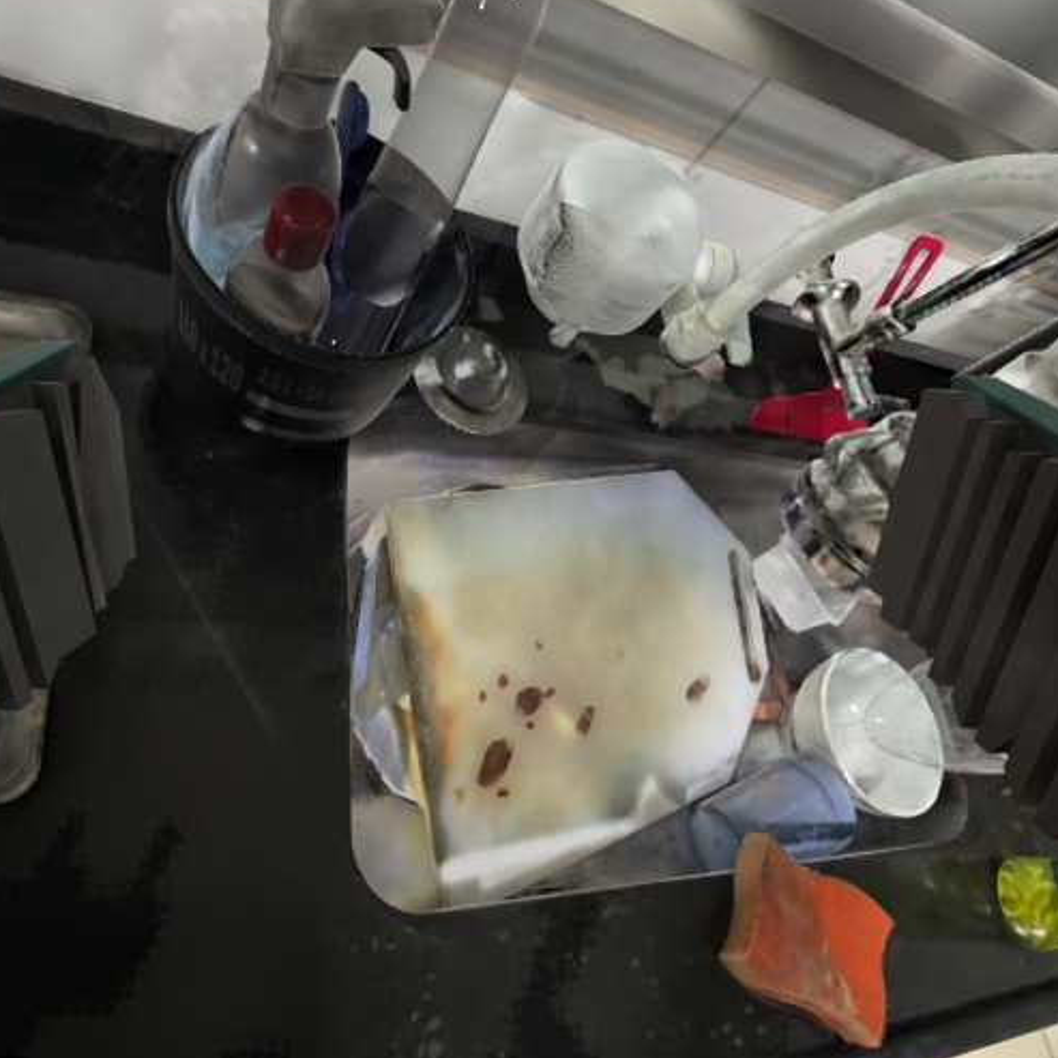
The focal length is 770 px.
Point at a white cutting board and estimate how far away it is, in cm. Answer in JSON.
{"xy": [606, 625], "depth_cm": 60.5}
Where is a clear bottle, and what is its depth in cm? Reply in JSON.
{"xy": [406, 232], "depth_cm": 43.2}
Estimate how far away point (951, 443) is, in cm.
6.9
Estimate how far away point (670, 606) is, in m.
0.648
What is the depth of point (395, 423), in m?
0.589
